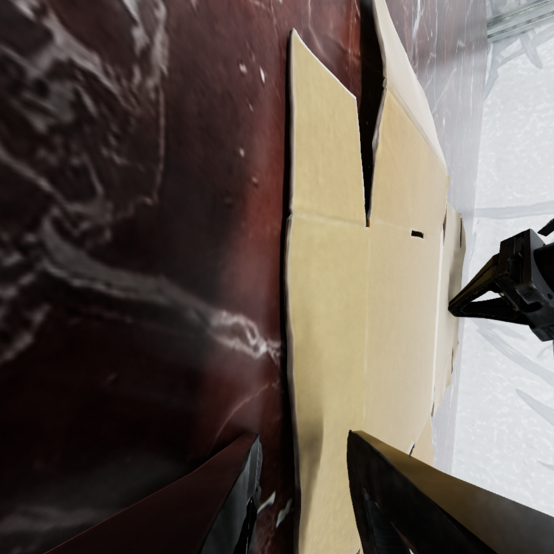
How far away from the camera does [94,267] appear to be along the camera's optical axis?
0.048 meters

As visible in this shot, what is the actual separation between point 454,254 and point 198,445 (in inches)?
14.88

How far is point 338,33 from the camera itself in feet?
0.339

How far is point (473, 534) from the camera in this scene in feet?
0.099

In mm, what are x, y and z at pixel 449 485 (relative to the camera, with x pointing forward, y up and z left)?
(43, -32, -26)

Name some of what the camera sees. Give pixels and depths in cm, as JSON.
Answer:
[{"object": "brown cardboard box", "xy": [342, 290], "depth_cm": 10.5}]

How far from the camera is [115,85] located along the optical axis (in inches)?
1.91

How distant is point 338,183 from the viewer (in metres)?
0.098

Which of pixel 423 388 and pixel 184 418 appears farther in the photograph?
pixel 423 388

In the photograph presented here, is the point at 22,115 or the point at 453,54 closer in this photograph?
the point at 22,115

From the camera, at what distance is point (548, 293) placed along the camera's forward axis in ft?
0.755

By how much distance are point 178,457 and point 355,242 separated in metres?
0.086

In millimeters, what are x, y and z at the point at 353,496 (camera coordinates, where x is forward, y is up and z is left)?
(74, -57, -20)

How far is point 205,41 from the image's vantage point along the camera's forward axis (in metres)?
0.061

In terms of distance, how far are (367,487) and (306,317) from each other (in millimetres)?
45

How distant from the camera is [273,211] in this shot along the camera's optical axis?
8.2 centimetres

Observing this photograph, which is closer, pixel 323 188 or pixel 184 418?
pixel 184 418

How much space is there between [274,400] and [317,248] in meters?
0.050
